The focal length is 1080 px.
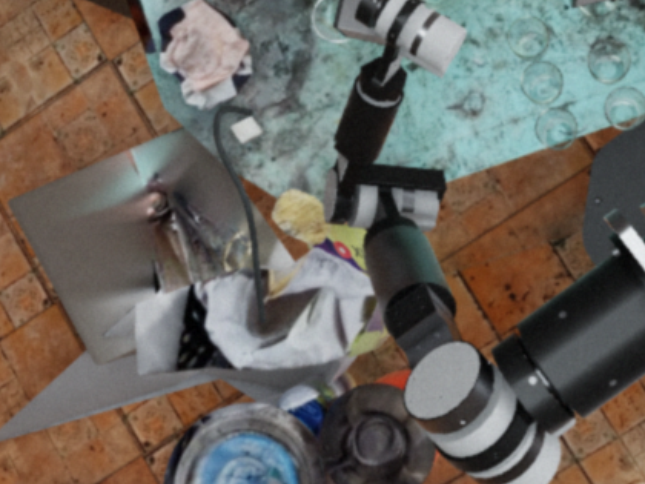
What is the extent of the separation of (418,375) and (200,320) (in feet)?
2.40

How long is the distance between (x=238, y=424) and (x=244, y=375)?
0.992ft

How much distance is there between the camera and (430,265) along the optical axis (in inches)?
49.76

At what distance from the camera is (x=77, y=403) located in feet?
7.75

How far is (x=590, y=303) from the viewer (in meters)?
1.09

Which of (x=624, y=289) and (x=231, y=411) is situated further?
(x=231, y=411)

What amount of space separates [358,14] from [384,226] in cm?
28.2

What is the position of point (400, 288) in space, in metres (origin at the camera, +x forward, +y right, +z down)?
(1.228, 0.088, 0.051)

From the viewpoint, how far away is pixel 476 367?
110.7cm

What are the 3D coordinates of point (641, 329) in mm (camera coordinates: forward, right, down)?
(1070, 317, 87)

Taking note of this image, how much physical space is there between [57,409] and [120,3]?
34.07 inches

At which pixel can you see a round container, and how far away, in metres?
(248, 460), 2.016 metres

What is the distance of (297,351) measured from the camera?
73.02 inches

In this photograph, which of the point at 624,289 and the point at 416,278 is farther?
the point at 416,278

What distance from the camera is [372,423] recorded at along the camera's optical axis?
76.55 inches

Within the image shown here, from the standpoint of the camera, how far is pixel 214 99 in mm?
1736

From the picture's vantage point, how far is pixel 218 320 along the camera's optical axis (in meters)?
1.82
